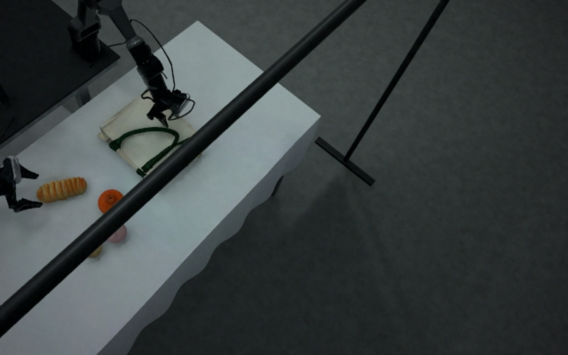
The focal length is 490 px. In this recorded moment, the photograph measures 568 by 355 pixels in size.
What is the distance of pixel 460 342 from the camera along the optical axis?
8.007 ft

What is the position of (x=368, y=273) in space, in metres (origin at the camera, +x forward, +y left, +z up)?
(2.510, -0.430, -0.489)

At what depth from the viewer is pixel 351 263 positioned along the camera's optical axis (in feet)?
8.259

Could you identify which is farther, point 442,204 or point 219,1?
point 219,1

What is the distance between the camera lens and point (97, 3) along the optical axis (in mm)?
1418

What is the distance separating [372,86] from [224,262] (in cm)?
142.5

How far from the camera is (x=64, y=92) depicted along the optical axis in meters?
1.724

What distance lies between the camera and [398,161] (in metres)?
2.834

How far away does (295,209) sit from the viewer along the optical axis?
8.503 ft

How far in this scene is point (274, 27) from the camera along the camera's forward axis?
3.103 m

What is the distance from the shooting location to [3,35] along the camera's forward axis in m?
1.779

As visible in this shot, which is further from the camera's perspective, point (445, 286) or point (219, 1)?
point (219, 1)

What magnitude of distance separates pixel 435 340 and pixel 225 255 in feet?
3.636

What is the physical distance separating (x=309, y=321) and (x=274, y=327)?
6.66 inches

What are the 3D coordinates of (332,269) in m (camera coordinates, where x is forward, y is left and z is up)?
(2.486, -0.243, -0.462)

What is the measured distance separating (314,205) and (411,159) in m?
0.670

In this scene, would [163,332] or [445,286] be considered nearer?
[163,332]
